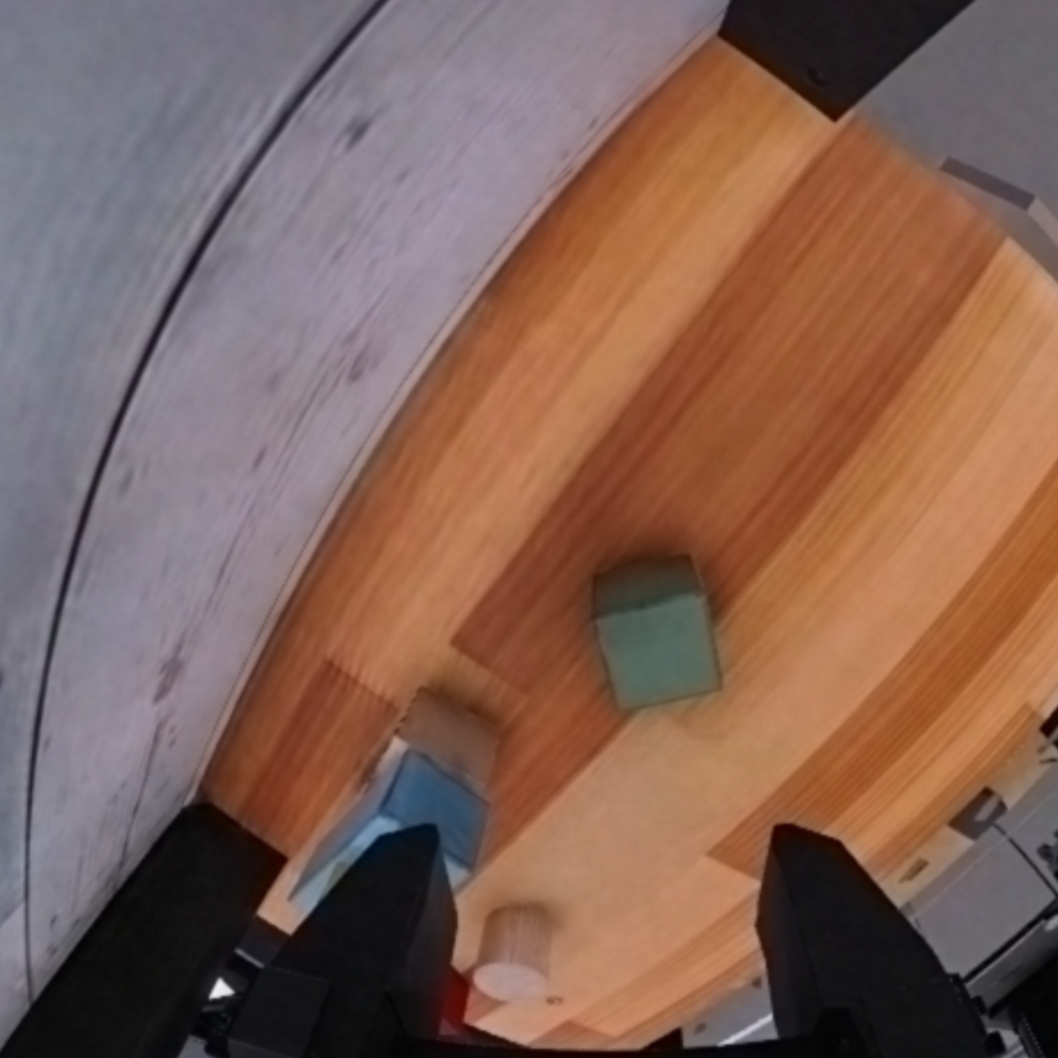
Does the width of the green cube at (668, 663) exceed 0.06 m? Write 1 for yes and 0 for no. 0
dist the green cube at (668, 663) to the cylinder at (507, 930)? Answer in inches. It's about 5.5 in.
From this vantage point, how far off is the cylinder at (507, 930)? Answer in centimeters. Approximately 20.4 cm.
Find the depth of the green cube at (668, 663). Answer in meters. I'd say 0.158 m.
